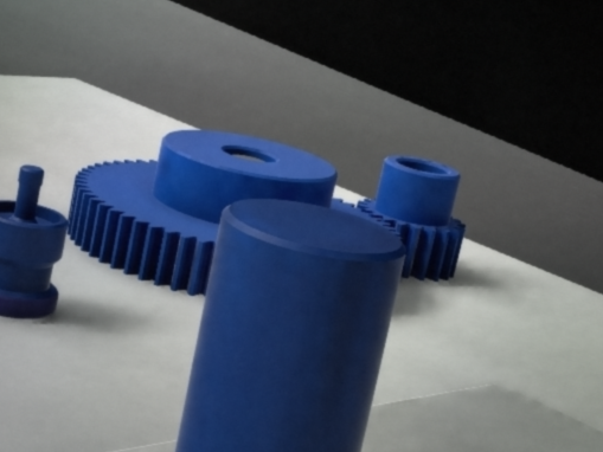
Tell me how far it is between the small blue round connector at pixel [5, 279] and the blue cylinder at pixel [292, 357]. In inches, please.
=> roughly 5.0 inches
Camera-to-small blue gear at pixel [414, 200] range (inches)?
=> roughly 12.7 inches
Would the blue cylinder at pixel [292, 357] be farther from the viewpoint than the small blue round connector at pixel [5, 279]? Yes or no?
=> no
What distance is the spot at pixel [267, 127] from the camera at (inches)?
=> roughly 19.2 inches
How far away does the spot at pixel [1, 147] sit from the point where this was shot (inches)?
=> roughly 14.2 inches
